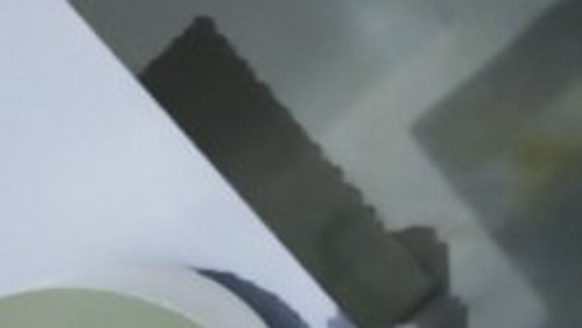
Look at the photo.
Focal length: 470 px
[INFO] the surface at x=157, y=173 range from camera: 14.5 centimeters
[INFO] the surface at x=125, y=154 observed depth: 14.5 centimeters
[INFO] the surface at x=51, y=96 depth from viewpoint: 14.5 centimeters
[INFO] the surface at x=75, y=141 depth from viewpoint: 14.4 centimeters
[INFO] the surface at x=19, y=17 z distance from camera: 14.7 centimeters
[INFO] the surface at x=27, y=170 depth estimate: 14.2 centimeters
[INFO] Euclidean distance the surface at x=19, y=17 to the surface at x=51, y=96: 2.5 centimeters
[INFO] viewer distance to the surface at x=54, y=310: 9.3 centimeters
